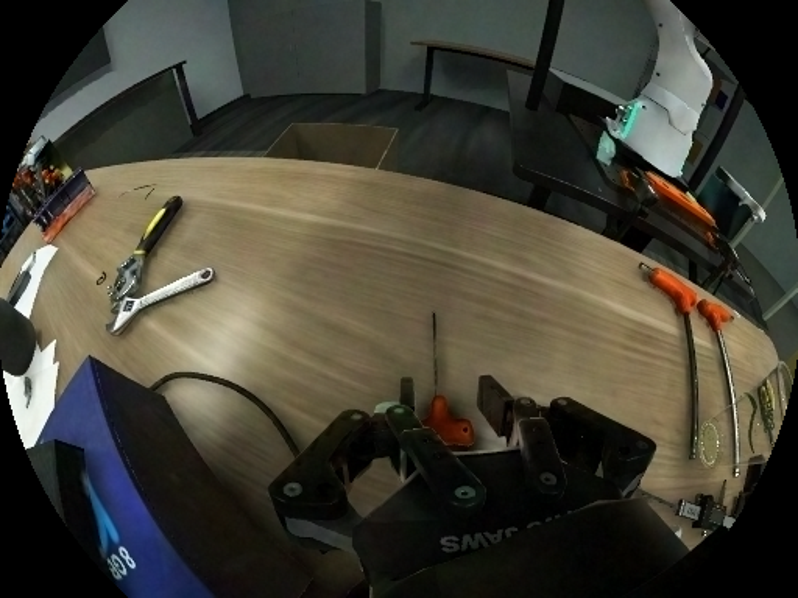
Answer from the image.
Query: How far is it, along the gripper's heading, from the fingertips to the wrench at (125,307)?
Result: 3.5 centimeters
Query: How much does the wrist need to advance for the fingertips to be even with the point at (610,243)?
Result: 12.4 centimeters
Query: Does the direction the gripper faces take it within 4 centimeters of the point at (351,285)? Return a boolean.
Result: false
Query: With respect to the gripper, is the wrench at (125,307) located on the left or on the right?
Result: left
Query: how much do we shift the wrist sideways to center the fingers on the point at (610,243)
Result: 23.8 centimeters right
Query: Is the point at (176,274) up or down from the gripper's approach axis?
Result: up
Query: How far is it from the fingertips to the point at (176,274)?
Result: 27.7 centimeters
